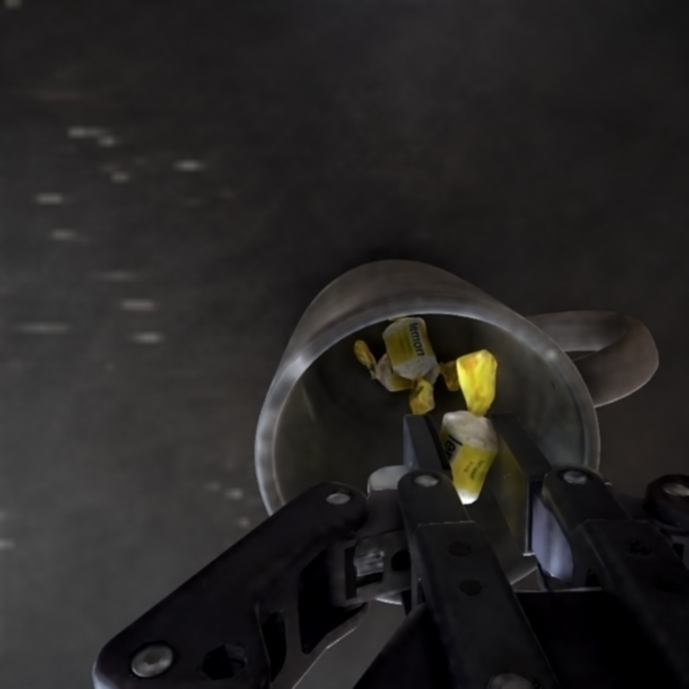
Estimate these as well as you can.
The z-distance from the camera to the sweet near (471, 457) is 155 millimetres.
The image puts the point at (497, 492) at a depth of 159 millimetres.
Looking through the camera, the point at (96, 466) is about 271 millimetres away.
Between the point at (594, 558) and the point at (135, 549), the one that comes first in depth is the point at (594, 558).
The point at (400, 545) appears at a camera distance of 117 millimetres.
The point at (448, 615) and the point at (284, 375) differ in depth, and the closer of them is the point at (448, 615).
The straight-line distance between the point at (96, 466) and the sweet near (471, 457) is 189 millimetres.
